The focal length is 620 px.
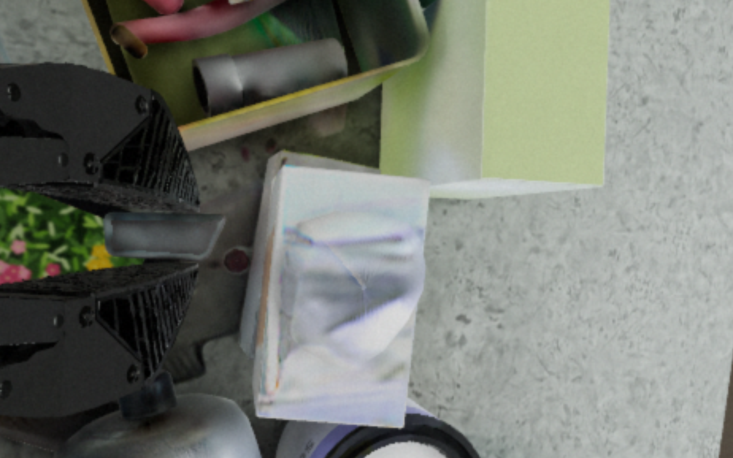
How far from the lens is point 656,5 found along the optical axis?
1.415 feet

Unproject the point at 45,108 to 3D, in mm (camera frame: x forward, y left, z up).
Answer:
(115, 59, 22)

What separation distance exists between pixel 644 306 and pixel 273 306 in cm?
29.6

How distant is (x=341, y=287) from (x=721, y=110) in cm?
35.4

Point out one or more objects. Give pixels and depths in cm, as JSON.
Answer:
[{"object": "small grey block", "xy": [140, 235], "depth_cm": 19.5}, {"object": "white box", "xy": [346, 325], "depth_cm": 24.5}, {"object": "green carton", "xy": [511, 27], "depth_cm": 25.4}]

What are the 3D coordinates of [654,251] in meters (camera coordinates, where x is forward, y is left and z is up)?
(0.432, -0.201, -0.016)

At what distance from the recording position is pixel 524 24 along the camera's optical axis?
255 millimetres

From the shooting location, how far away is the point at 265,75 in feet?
0.93

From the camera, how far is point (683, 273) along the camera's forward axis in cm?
44.0

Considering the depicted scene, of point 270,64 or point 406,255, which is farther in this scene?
point 270,64

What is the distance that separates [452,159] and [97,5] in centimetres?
20.0

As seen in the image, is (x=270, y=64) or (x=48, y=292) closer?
(x=48, y=292)

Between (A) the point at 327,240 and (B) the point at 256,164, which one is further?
(B) the point at 256,164

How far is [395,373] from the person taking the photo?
26.2 cm

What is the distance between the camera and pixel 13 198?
30.0cm

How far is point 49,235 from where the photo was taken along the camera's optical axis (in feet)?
1.00

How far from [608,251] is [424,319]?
0.14 m

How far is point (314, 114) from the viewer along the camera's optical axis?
35.7cm
